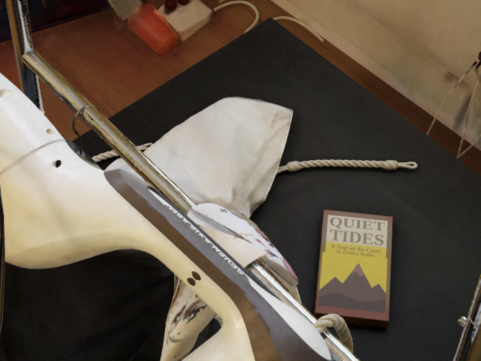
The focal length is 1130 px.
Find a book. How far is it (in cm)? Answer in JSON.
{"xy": [368, 238], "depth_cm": 170.3}
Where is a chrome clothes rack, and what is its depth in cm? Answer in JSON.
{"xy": [15, 8], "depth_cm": 135.3}
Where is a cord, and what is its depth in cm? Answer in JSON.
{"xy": [324, 162], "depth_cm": 180.7}
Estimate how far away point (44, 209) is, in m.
0.94
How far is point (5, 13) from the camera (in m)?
2.71
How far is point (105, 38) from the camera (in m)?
2.66
